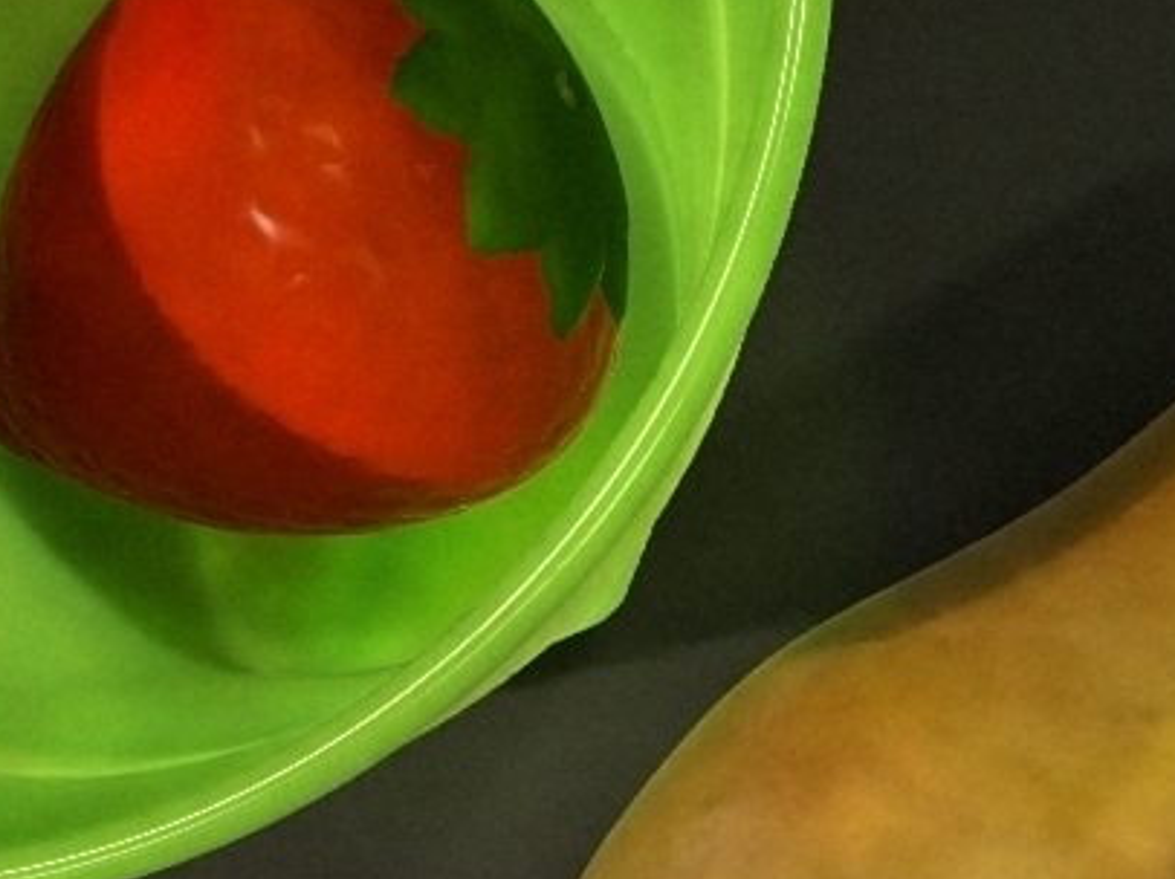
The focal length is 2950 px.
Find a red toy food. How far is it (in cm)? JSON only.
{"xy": [342, 273], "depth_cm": 19.3}
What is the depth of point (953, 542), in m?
0.234
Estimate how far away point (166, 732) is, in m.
0.186
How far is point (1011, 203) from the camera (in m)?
0.236
